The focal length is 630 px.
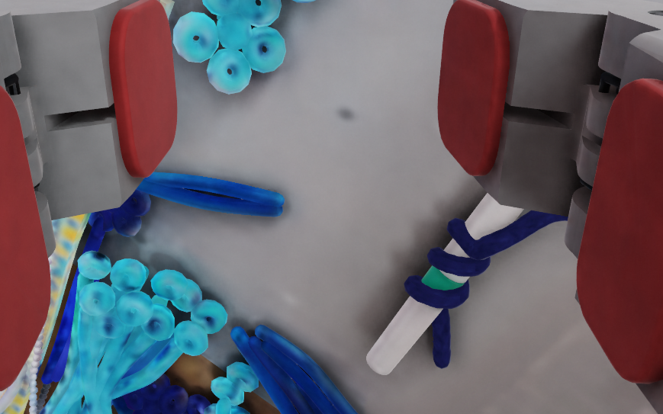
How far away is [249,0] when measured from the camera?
206mm

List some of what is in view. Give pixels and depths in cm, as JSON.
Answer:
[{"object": "dark blue pipe cleaner", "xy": [535, 222], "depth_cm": 20.1}, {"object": "light blue flower", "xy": [234, 21], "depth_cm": 20.7}]

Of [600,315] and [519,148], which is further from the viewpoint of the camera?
[519,148]

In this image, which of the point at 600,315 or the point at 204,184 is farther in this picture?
the point at 204,184

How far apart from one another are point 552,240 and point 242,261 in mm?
123

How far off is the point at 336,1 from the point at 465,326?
0.422 ft

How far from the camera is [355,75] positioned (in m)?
0.22

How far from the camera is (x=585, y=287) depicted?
8.0 cm

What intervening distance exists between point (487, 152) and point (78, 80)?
7.0cm

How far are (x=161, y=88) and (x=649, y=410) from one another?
0.683ft

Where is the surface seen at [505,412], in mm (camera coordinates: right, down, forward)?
(69, 81, 254)

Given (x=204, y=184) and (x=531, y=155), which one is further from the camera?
(x=204, y=184)

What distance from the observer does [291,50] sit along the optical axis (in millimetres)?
221

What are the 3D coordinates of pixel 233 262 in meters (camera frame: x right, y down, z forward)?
(-0.041, 0.024, 0.268)

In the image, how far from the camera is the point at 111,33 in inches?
4.07

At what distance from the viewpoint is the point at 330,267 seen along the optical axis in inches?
9.96

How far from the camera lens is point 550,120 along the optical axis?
0.357 feet

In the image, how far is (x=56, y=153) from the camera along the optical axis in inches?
4.05
